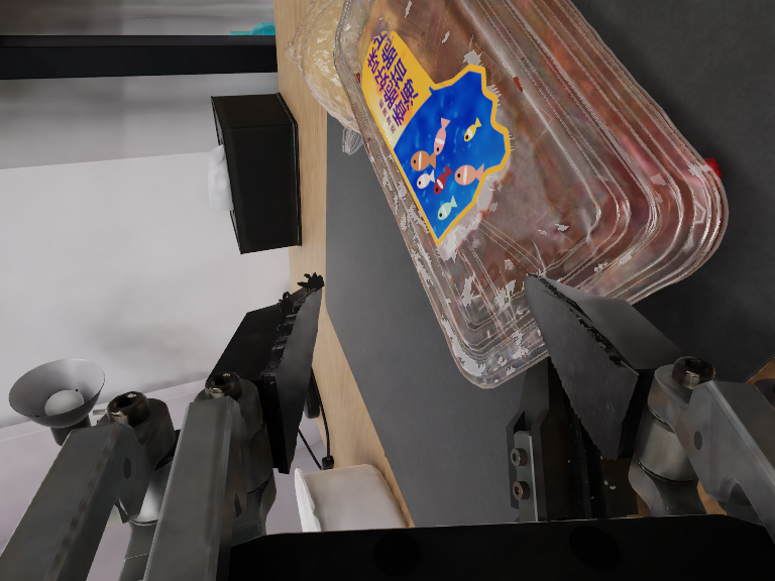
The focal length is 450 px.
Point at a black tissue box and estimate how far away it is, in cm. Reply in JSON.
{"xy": [251, 132], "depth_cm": 57.1}
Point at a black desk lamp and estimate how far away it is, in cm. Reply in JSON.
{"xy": [65, 381], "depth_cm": 74.9}
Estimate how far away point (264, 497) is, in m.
0.075
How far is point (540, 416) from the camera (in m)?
0.145
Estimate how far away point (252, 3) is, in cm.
129.9
